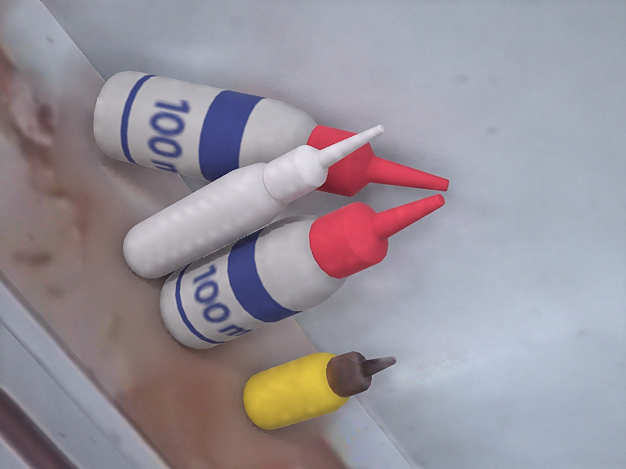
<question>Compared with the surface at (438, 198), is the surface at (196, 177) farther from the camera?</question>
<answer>yes</answer>
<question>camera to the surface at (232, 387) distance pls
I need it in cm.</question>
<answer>43.4 cm</answer>
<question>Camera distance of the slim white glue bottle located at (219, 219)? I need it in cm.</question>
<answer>37.4 cm</answer>
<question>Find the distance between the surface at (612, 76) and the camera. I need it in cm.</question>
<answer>34.6 cm</answer>
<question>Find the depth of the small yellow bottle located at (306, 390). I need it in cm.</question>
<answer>40.8 cm</answer>
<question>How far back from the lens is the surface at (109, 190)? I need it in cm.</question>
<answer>42.1 cm</answer>
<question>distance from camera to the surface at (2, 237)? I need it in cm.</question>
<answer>37.5 cm</answer>
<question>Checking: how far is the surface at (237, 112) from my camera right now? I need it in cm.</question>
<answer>38.6 cm</answer>
